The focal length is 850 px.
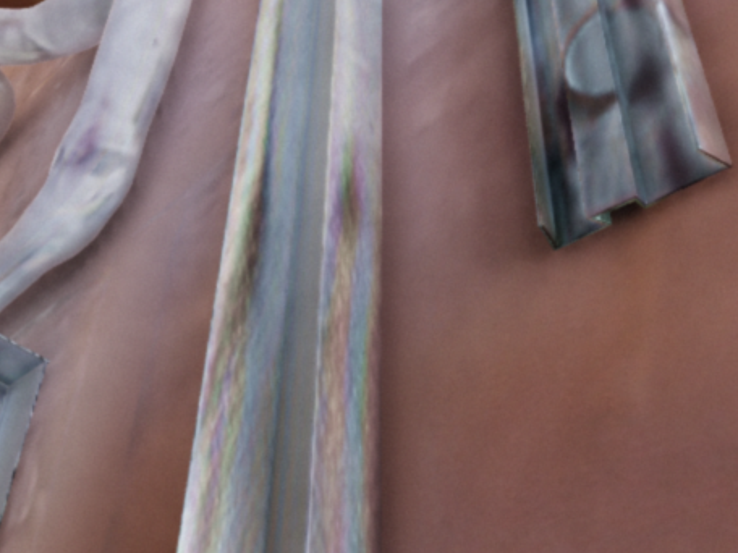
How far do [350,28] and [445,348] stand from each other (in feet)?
0.404

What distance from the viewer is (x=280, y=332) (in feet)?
0.822

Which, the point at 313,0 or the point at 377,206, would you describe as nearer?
the point at 377,206

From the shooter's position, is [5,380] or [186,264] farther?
[5,380]

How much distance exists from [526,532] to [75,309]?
0.279 m

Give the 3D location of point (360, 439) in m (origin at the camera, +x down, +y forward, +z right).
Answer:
(0.037, 0.195, -0.002)

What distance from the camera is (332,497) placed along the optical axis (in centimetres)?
18.0

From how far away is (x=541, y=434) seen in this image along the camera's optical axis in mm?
171

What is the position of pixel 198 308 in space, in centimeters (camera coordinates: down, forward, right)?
(1.1, 30.0, -6.0)

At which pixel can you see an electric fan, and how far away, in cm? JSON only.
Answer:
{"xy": [139, 15], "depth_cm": 41.8}

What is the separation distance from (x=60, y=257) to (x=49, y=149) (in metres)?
0.191

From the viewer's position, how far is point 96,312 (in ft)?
1.203

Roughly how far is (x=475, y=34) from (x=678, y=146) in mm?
94

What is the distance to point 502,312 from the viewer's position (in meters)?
0.193

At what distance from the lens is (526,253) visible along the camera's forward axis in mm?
196

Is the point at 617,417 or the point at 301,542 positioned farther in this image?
the point at 301,542

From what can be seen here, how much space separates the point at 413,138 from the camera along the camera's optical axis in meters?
0.250

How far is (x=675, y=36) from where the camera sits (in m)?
0.181
